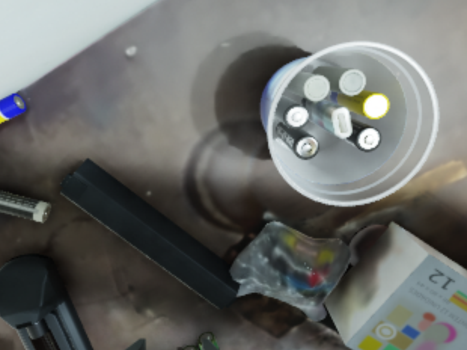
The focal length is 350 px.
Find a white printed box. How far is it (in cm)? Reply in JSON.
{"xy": [380, 293], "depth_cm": 23.0}
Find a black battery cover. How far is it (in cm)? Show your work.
Pixel: (152, 227)
Edges: (73, 175), (236, 297)
Span in pixels = √((236 − 73)² + (297 − 175)²) = 204 px
Actual span ≈ 14.9 cm
Depth = focal length × actual span / span in pixels = 350 × 14.9 / 204 = 25.6 cm
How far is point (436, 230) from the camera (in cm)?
25.8
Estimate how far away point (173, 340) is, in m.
0.288
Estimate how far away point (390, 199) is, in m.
0.254
